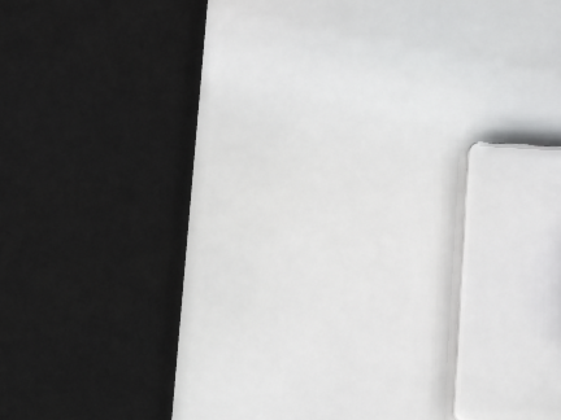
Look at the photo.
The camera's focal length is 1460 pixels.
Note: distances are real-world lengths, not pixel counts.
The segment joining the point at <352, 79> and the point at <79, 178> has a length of 5.6 centimetres.
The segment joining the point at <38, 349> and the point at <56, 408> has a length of 1.2 centimetres.
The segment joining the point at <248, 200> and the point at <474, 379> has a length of 5.3 centimetres.
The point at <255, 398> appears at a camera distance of 26.3 centimetres.
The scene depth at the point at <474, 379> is 25.1 centimetres.
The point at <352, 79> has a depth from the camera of 27.0 centimetres.
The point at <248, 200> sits 26.8 centimetres from the camera.
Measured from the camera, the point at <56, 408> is 27.4 centimetres away.
